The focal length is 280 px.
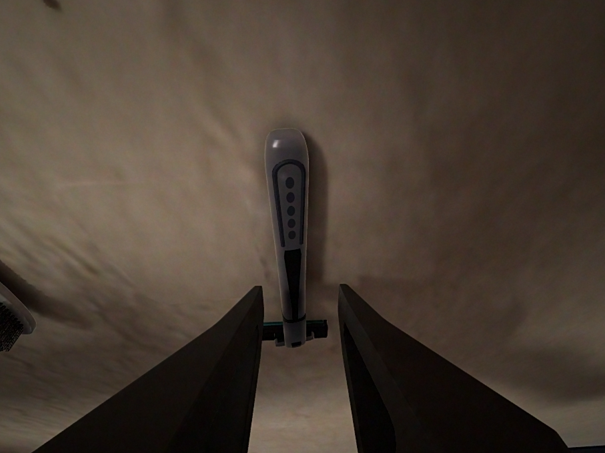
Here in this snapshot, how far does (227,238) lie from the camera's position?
0.109 metres

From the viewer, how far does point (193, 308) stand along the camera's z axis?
144 millimetres

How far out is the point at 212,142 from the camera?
8.1cm

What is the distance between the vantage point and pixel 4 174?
8.8 centimetres

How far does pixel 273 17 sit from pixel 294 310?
102 mm

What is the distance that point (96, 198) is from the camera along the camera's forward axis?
0.310 feet

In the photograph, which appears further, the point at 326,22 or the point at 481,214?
the point at 481,214

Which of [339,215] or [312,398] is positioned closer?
[339,215]

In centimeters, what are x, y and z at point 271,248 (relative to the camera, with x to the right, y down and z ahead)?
(-1.2, 0.8, 11.4)

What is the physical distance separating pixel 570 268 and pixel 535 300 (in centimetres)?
2.8

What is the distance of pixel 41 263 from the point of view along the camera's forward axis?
117 millimetres

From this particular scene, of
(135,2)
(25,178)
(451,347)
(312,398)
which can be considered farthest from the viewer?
(312,398)

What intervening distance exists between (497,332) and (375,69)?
0.185m

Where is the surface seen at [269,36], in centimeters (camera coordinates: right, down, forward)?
(-0.7, -4.4, 6.2)

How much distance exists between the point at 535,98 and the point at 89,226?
146 millimetres

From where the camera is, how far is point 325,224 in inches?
4.14

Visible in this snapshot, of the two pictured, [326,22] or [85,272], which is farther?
[85,272]

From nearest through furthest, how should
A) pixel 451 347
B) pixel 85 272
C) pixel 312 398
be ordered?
pixel 85 272 < pixel 451 347 < pixel 312 398

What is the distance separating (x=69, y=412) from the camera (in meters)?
0.252

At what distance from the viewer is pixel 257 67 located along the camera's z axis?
0.067 meters

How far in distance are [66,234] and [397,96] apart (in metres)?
0.121

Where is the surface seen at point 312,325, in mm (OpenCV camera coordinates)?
(7, 53, 154)

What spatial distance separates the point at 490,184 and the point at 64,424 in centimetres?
38.9
